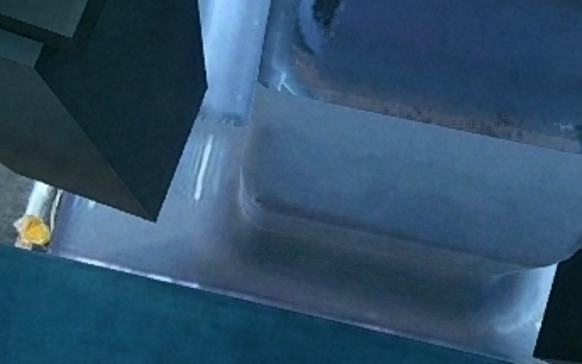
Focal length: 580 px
> distance camera the surface at (x=214, y=93)
A rough figure will do.
59 centimeters
> distance camera the surface at (x=290, y=314)
A rough figure will do.
19 centimeters
> distance camera the surface at (x=202, y=354)
A rough figure will do.
19 centimeters
> distance camera the surface at (x=61, y=29)
A rough figure will do.
20 centimeters
> distance camera the surface at (x=14, y=77)
A rough figure will do.
23 centimeters
> distance camera the surface at (x=439, y=55)
A rough figure will do.
32 centimeters
> Can you tell how far the surface at (x=17, y=154) is from the camera? A rough figure will do.
42 centimeters
